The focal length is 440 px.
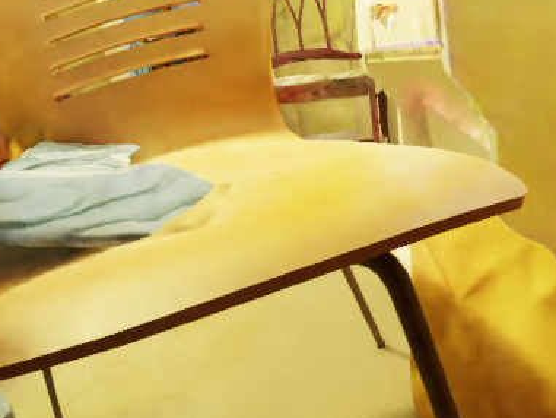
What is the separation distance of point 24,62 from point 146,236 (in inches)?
17.47

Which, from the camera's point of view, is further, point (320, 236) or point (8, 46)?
point (8, 46)

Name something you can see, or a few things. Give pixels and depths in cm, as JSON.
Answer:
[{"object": "wooden chair", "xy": [234, 255], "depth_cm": 20.4}, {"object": "blue cloth", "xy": [88, 177], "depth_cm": 30.8}]

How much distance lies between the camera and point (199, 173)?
14.07 inches

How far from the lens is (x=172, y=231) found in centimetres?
24.0

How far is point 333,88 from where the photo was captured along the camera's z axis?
56.85 inches

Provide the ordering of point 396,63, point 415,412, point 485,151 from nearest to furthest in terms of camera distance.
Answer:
point 415,412, point 396,63, point 485,151

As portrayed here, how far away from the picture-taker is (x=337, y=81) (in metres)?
1.431

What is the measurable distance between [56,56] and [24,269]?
0.395 metres

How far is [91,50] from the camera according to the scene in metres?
0.539

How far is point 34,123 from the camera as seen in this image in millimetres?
525

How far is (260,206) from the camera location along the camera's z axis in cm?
24.2

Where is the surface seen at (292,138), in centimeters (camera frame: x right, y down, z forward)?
(1.7, -8.6, 53.4)

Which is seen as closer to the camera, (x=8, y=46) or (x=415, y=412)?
(x=8, y=46)

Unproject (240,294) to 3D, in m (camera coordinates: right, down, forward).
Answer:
(-0.016, 0.036, 0.188)

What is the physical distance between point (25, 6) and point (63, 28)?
7.4 cm

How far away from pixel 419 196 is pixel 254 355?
687 millimetres

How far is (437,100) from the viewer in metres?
0.953
